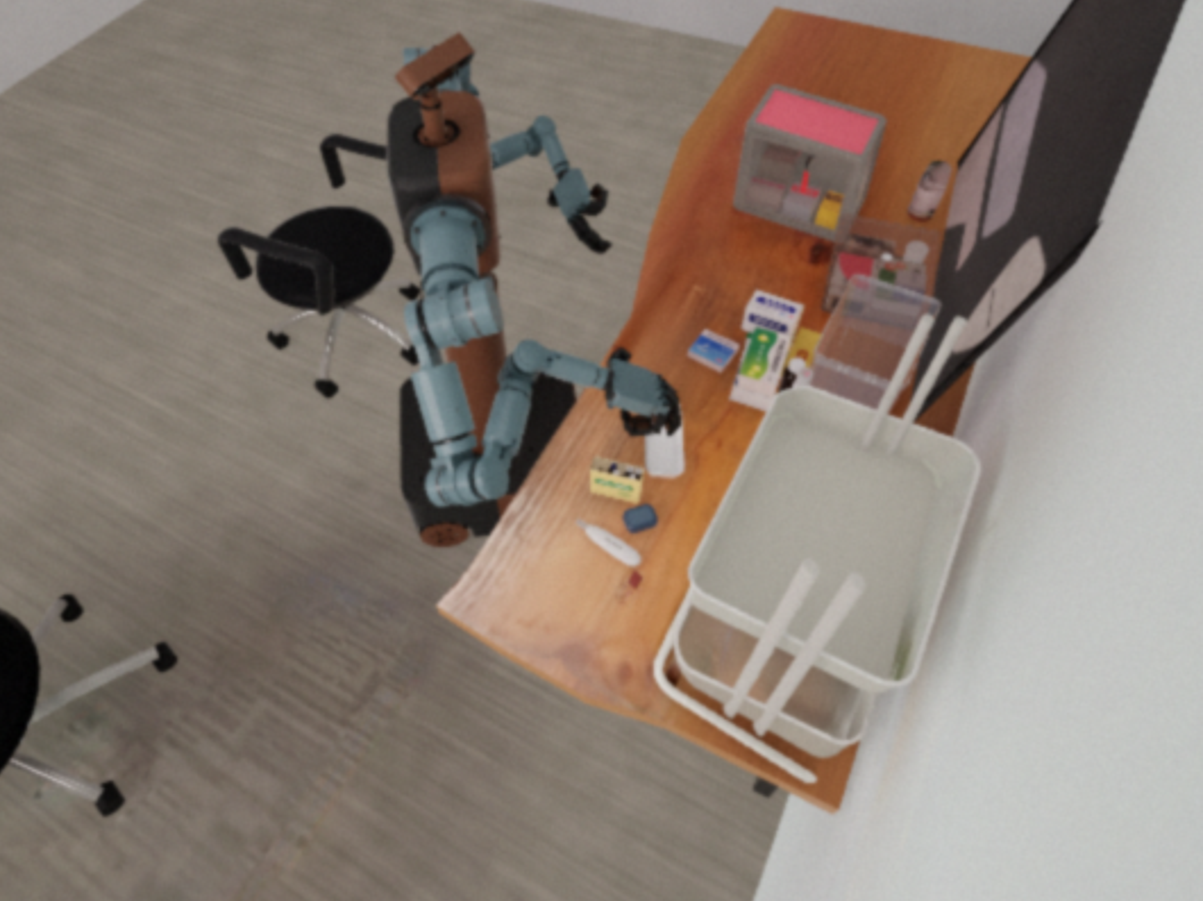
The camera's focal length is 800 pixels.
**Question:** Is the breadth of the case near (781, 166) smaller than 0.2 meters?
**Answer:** No.

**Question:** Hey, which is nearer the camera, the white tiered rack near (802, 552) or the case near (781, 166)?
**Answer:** The white tiered rack.

